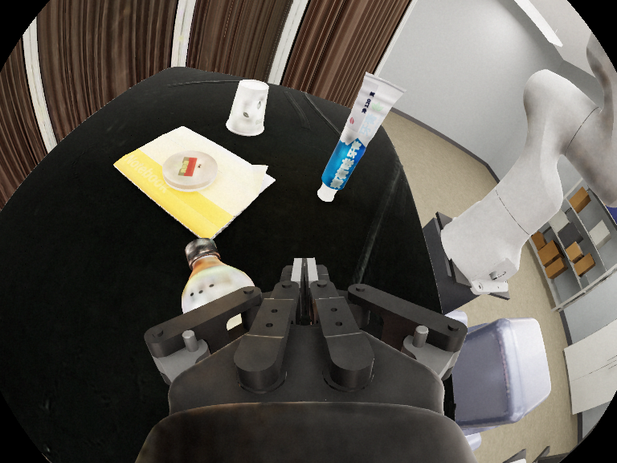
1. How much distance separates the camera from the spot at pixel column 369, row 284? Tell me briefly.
It's 294 mm away.
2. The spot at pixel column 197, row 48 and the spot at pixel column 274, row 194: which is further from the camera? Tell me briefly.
The spot at pixel column 197, row 48, it's more distant.
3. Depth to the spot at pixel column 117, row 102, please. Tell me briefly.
360 mm.
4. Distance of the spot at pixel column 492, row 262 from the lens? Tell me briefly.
The camera is 319 mm from the spot at pixel column 492, row 262.
